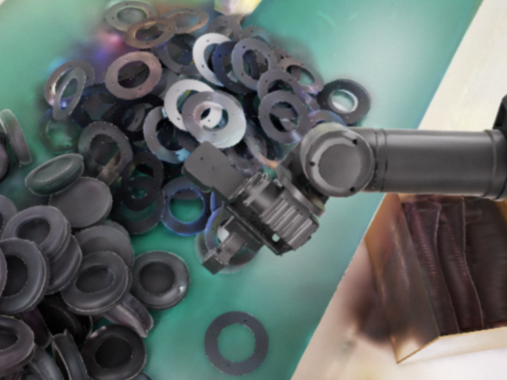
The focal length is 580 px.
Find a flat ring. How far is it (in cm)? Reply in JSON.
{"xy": [118, 91], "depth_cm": 95.1}
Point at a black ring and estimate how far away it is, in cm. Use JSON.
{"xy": [116, 359], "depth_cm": 82.2}
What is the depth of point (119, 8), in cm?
112.3
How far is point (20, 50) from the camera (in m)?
1.067
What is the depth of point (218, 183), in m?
0.724
